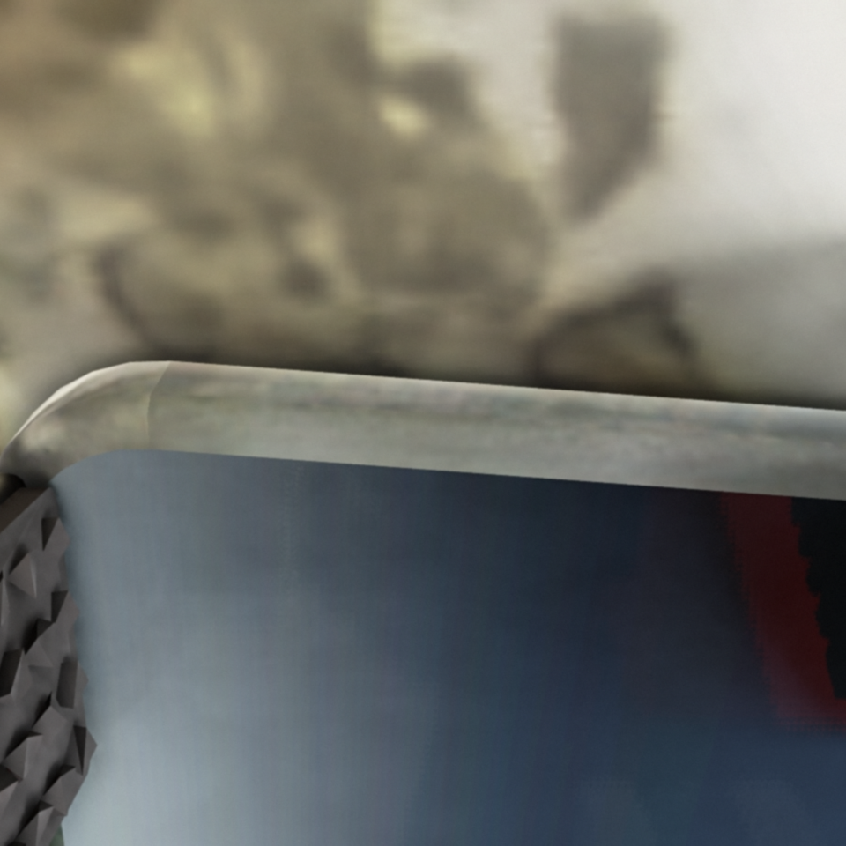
[request] Could you tell me the side and height adjustment to line the gripper up with the surface at (237, 820), in mm?
[reply] 20 mm left, then 21 mm down.
[request] Please report the up or down distance, in the wrist camera image, between the gripper's pointing line and the surface at (202, 796). I need it in mm.
[reply] 18 mm down.
[request] Align with the surface at (649, 841): left or right?
[reply] Right.
[request] Should you shift left or right to be lined up with the surface at (202, 796)?
[reply] Left.
[request] Along the approach direction, how far must the gripper still advance to reach the surface at (649, 841), in mm?
[reply] 6 mm.
[request] From this vantage point, how far off is the surface at (202, 796), in mm?
[reply] 82 mm.
